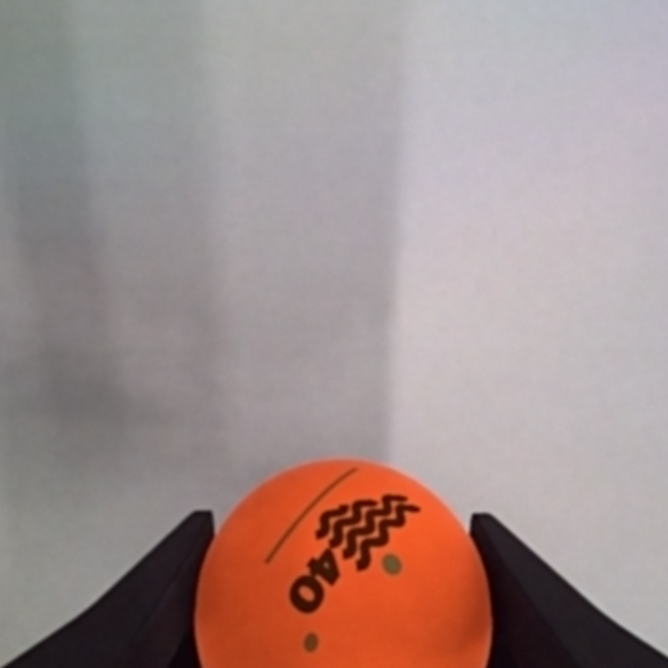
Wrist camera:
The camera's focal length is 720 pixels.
- the orange ping pong ball near (340, 571) depth from viewpoint: 3.3 inches
- camera depth of the point at (480, 599): 3.6 inches
- the point at (258, 604) depth estimate: 3.4 inches
- camera-to-point at (222, 638) distance: 3.5 inches
